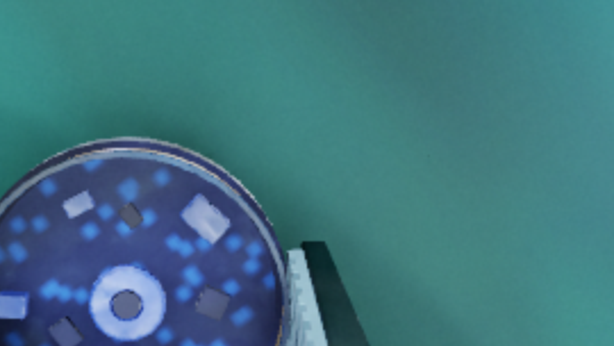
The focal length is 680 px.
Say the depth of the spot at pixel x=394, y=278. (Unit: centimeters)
That's 19.6 centimeters.

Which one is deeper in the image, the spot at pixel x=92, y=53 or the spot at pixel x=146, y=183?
The spot at pixel x=92, y=53, it's more distant.

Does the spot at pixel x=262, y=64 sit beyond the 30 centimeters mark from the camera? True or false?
false

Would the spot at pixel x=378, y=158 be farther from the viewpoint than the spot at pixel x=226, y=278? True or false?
true

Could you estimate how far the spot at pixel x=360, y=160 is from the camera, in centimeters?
Around 18.8 centimeters.

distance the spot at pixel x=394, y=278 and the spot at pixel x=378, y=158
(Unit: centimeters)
Around 3.4 centimeters.

